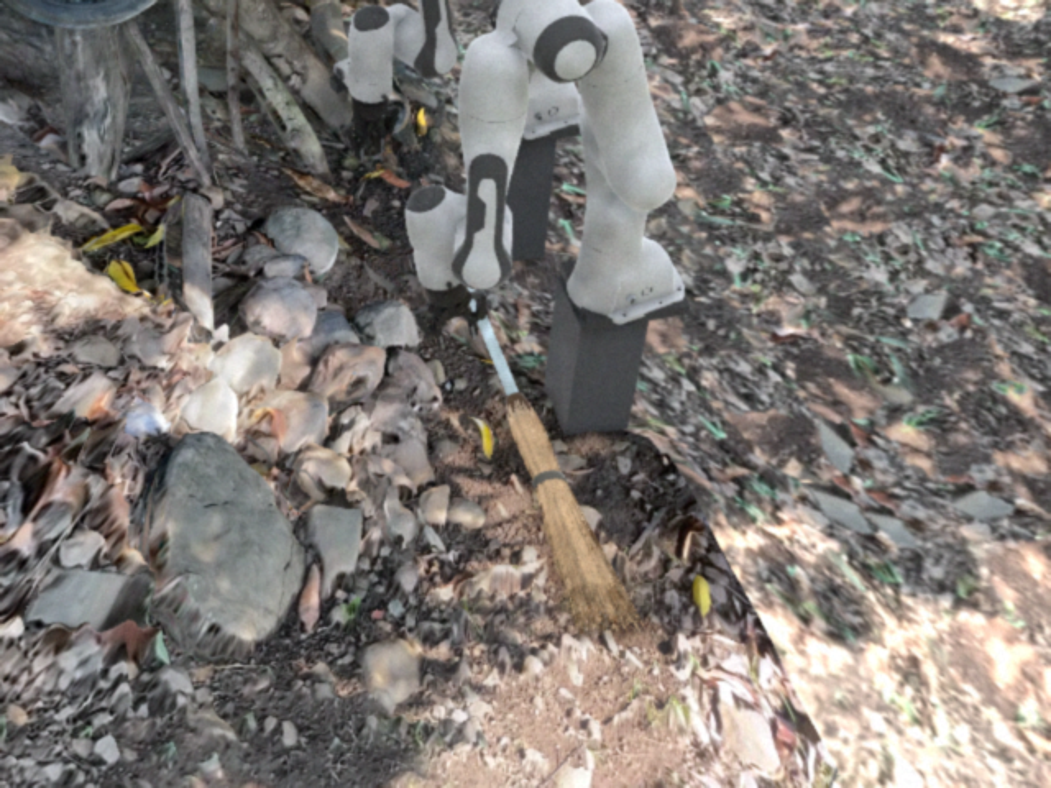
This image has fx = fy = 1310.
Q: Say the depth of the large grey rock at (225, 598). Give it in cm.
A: From where the picture was taken, the large grey rock at (225, 598) is about 210 cm away.
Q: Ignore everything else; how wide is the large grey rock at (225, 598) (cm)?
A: The real-world width of the large grey rock at (225, 598) is close to 30 cm.
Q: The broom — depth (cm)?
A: The broom appears at a camera distance of 236 cm.
